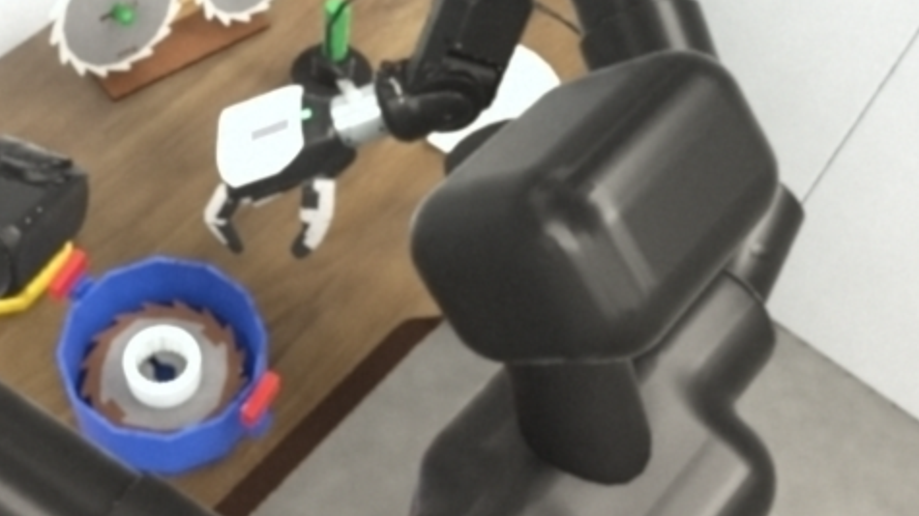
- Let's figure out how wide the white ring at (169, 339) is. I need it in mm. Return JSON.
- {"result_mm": 67}
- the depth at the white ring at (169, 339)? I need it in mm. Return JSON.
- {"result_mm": 1106}
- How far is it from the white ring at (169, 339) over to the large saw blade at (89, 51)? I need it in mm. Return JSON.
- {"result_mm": 339}
